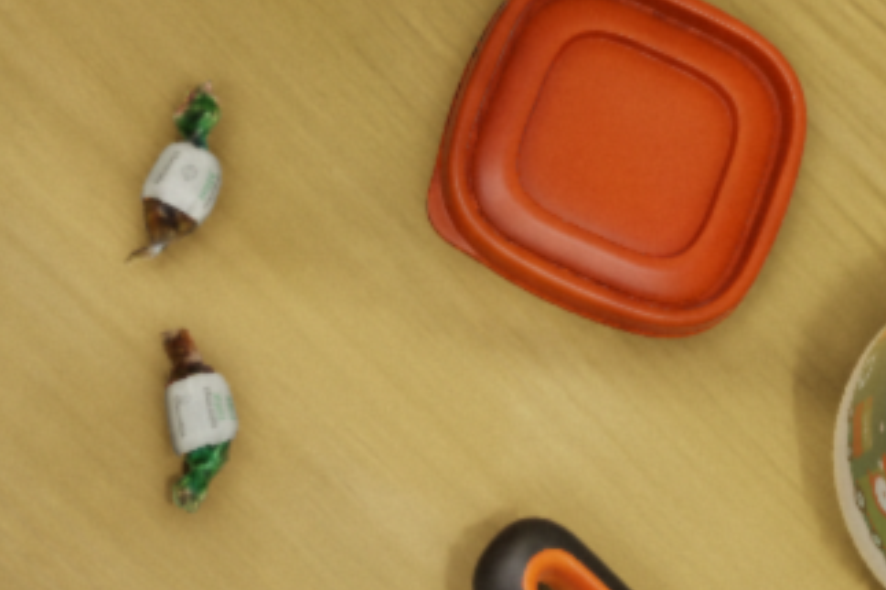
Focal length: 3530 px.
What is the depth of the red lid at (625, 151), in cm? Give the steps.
Actual size ≈ 11.4 cm
Endpoints: (460, 80), (784, 219)
Apparent size = √((784 - 460)² + (219 - 80)²) = 353 px
Depth = focal length × actual size / apparent size = 3530 × 11.4 / 353 = 114.0 cm
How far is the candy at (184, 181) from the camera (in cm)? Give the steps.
Actual size ≈ 5.5 cm
Endpoints: (152, 257), (219, 99)
Apparent size = √((219 - 152)² + (257 - 99)²) = 172 px
Depth = focal length × actual size / apparent size = 3530 × 5.5 / 172 = 112.9 cm
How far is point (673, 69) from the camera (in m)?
1.151
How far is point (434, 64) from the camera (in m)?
1.134
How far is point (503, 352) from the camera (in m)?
1.110
